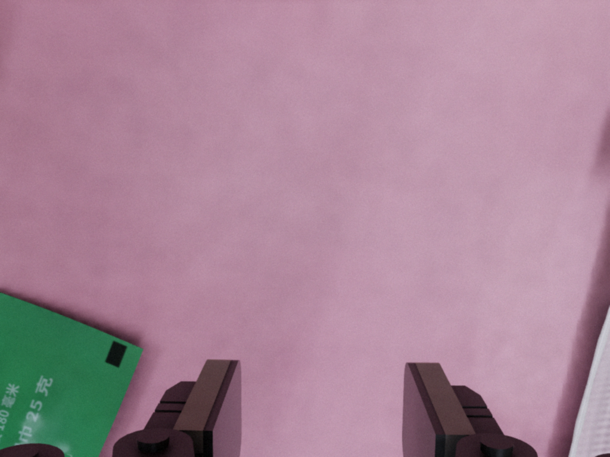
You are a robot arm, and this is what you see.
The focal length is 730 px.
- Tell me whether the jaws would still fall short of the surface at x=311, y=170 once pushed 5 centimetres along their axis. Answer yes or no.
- Yes
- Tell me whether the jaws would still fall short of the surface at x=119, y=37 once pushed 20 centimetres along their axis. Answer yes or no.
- No
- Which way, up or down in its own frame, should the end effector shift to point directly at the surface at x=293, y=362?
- Down
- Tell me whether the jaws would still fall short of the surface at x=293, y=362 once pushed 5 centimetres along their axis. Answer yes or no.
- Yes
